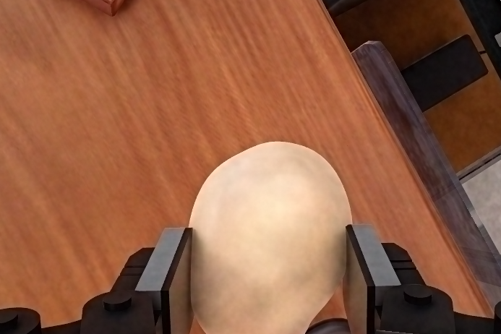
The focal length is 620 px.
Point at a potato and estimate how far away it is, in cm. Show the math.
Position in the image: (275, 207)
Edges: (192, 240), (346, 262)
Size in the image = sqrt((346 - 192)**2 + (262 - 240)**2) = 156 px
True size ~ 3.7 cm
Depth = focal length * true size / size in the image = 620 * 3.7 / 156 = 14.7 cm
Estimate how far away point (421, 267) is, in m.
0.27
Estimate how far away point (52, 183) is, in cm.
23.4
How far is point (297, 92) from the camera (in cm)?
26.3
